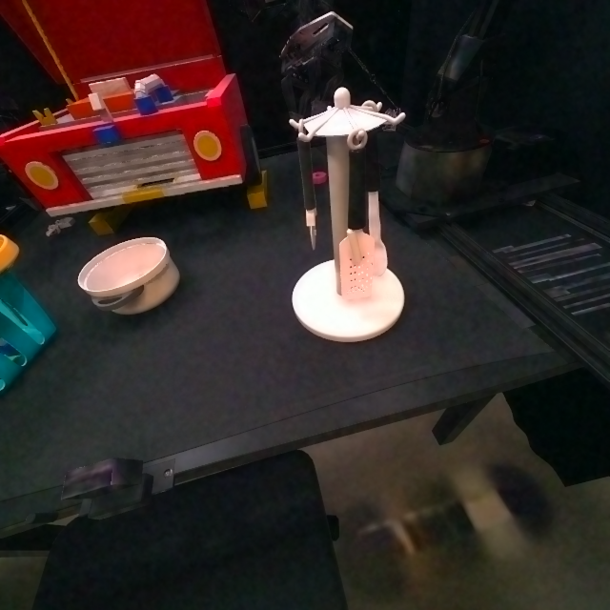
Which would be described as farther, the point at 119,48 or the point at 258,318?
the point at 119,48

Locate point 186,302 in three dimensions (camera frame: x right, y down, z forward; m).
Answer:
(-0.167, -0.003, 0.374)

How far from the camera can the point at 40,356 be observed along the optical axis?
0.339 meters

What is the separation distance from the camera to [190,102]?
0.453 metres

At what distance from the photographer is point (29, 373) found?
0.323 meters

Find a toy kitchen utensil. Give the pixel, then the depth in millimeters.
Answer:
(305, 170), 227 millimeters

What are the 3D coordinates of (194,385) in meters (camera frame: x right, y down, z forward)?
(-0.117, 0.086, 0.282)

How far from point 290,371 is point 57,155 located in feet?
1.518

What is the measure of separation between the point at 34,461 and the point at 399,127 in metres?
0.951

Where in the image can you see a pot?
(125, 274)

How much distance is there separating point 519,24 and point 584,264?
0.409 metres

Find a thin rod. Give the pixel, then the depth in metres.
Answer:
(71, 85), 0.436 metres

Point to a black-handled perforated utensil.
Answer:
[357,172]

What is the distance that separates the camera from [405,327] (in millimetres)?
297

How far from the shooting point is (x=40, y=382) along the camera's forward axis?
311 millimetres

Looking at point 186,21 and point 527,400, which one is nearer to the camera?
point 186,21

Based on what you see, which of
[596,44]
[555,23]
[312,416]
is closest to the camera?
[312,416]

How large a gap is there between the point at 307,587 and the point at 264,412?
0.777 feet

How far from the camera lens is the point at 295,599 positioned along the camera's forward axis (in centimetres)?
30.2

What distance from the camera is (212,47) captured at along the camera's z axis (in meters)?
0.479

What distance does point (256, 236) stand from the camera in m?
0.468
